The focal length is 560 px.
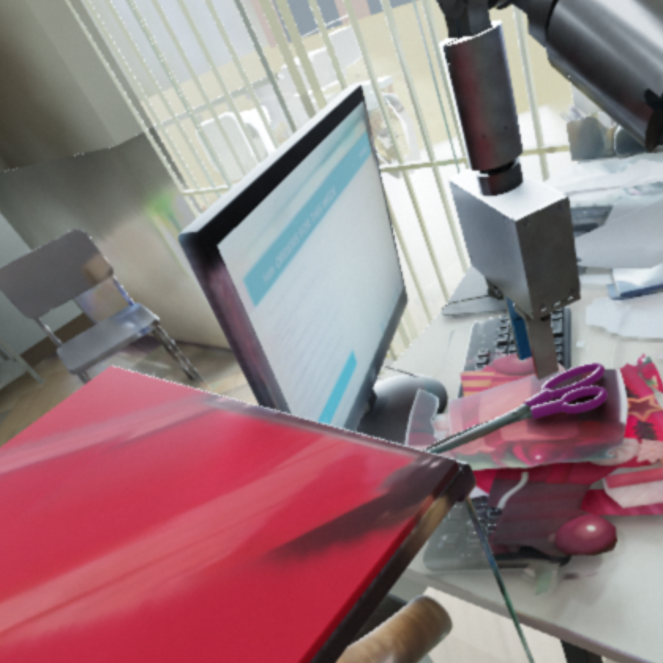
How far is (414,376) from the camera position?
81.3 centimetres

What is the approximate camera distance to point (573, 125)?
4.127ft

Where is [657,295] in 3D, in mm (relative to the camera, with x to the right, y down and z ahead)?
(473, -44, 742)

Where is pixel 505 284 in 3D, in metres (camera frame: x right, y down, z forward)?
(0.163, -0.032, 0.487)

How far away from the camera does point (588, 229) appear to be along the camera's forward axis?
3.226ft

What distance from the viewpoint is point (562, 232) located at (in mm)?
422

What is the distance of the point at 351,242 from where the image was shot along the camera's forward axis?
28.72 inches

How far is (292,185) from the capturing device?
60.3 cm

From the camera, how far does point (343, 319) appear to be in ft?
2.238

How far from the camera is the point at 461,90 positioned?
44.0cm

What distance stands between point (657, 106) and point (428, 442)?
40.6 centimetres
